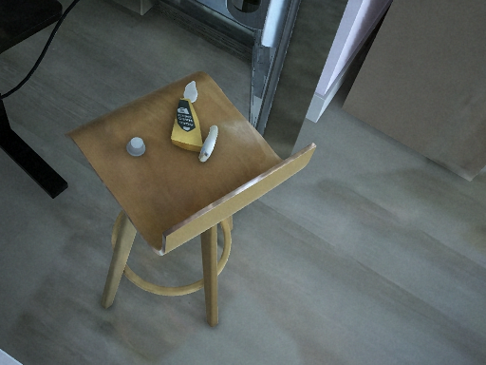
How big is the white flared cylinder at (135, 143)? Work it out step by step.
Physical size: about 3.8 cm
Endpoints: (135, 136), (135, 155)
Apparent size = 155 - 136 = 19 px
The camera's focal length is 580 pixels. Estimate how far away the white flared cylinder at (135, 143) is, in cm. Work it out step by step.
Distance = focal length * physical size / apparent size = 580 * 3.8 / 19 = 116.0 cm
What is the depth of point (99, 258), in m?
1.672
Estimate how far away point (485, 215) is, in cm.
196.1
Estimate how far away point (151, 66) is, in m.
2.083
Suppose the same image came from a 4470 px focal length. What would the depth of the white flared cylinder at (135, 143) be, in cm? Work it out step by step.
Distance = focal length * physical size / apparent size = 4470 * 3.8 / 19 = 894.0 cm
